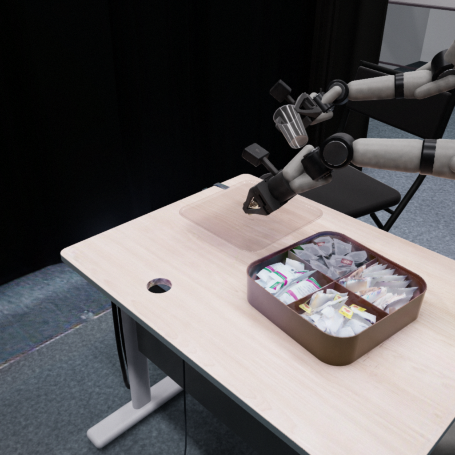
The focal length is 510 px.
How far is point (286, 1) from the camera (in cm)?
253.9
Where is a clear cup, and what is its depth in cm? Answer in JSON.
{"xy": [293, 127], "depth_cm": 120.9}
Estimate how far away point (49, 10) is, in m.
1.693
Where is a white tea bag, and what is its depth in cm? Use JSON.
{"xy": [356, 309], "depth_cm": 88.8}
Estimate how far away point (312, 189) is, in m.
1.770
